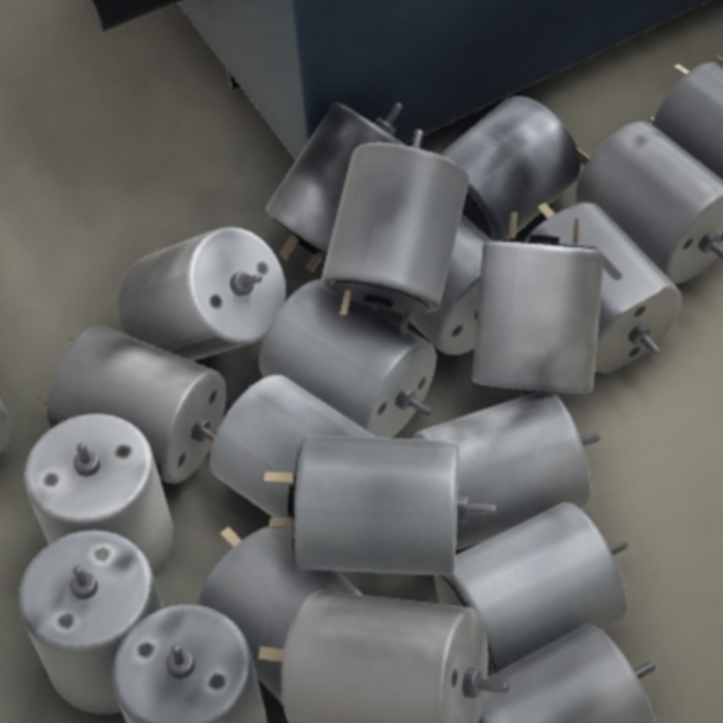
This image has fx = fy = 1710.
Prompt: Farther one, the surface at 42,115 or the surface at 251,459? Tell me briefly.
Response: The surface at 42,115 lies farther out.

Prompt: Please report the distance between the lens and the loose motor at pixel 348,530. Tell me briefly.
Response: Roughly 29.4 cm.

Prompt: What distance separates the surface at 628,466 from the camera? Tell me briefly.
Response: That's 34.4 cm.

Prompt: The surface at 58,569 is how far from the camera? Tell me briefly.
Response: 30.5 cm, roughly.

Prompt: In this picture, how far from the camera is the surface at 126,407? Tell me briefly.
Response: It's 33.1 cm away.

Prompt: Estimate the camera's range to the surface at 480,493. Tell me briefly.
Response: Depth: 31.7 cm.

